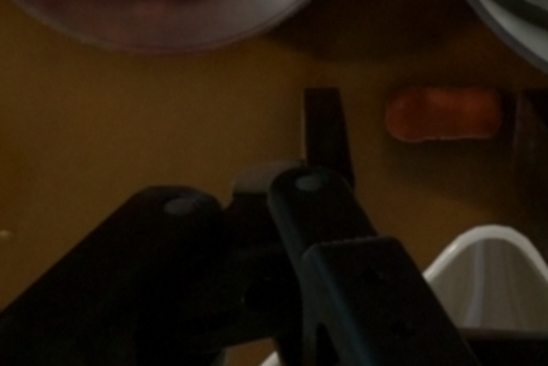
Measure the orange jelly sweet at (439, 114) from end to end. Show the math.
True size: about 2.4 cm
Edge pixels: (386, 114), (500, 114)
Apparent size = 500 - 386 = 114 px
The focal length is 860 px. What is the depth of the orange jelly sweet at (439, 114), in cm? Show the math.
Depth = focal length * true size / apparent size = 860 * 2.4 / 114 = 18.1 cm
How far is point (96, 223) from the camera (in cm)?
19.6
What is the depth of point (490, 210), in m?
0.194
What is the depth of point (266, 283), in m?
0.125
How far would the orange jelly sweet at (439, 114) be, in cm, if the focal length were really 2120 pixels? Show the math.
Depth = focal length * true size / apparent size = 2120 * 2.4 / 114 = 44.6 cm
